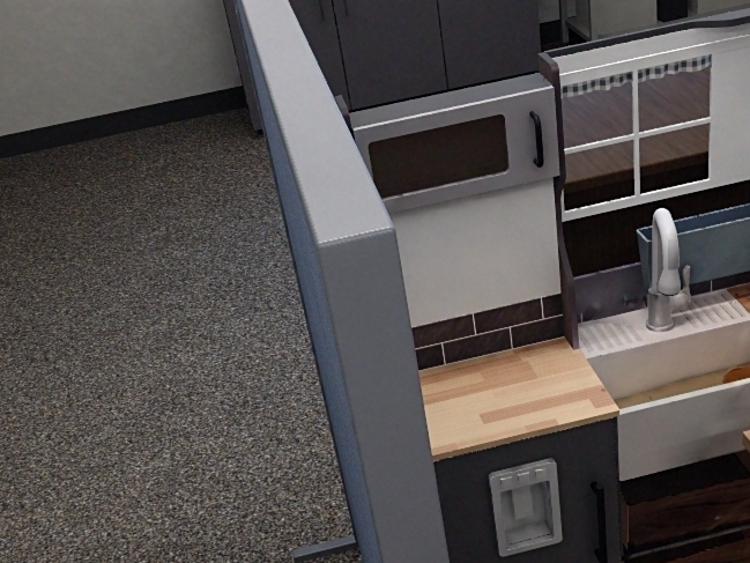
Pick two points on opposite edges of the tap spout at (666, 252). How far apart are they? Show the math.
Actual size ≈ 14.6 cm
Opposite edges: (666, 209), (666, 295)
Size in the image = 295 - 209 = 86 px
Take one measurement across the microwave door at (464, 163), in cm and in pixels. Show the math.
Actual size ≈ 15.1 cm
Opposite edges: (452, 107), (471, 195)
Size in the image = √((471 - 452)² + (195 - 107)²) = 90 px
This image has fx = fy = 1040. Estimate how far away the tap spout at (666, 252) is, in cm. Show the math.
Distance = focal length · actual size / size in the image = 1040 · 14.6 / 86 = 176.6 cm
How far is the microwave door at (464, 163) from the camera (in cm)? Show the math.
Distance = focal length · actual size / size in the image = 1040 · 15.1 / 90 = 174.5 cm
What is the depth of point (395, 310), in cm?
59.7
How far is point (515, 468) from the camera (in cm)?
172.7
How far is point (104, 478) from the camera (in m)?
2.635
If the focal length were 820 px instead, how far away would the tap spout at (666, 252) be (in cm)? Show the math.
Distance = focal length · actual size / size in the image = 820 · 14.6 / 86 = 139.2 cm
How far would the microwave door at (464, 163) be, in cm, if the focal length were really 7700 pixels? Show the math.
Distance = focal length · actual size / size in the image = 7700 · 15.1 / 90 = 1291.9 cm
